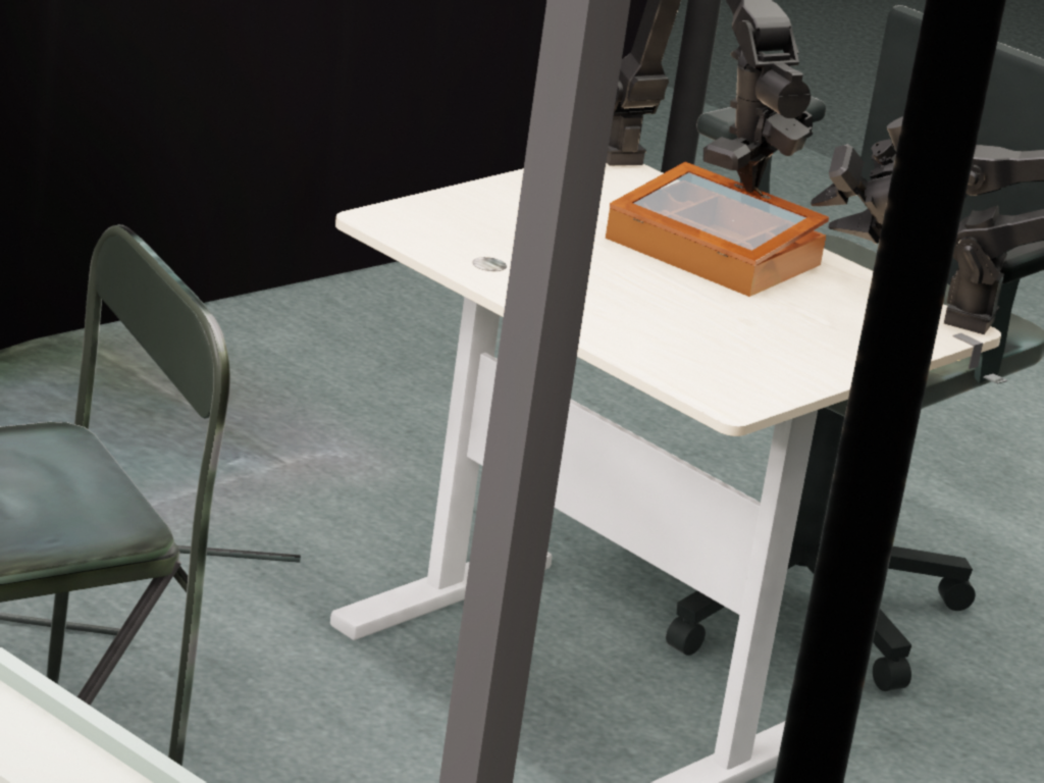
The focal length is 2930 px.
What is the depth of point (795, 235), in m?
4.274
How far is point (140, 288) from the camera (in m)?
3.888
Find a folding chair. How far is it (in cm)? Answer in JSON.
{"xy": [83, 545], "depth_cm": 376.8}
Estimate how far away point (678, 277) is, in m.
4.254
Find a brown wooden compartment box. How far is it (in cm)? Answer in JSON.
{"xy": [725, 246], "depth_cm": 423.0}
